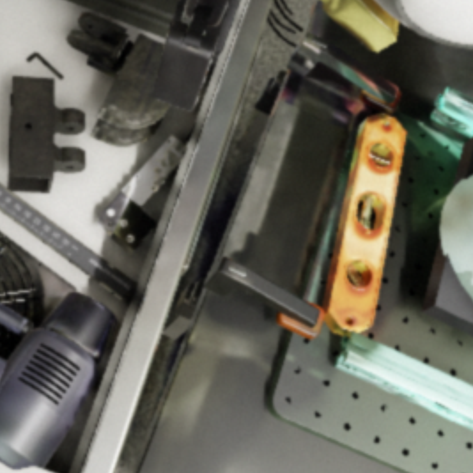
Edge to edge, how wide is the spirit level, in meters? 0.043 m.
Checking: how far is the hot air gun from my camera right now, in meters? 0.494 m.
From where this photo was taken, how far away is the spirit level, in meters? 0.656 m.
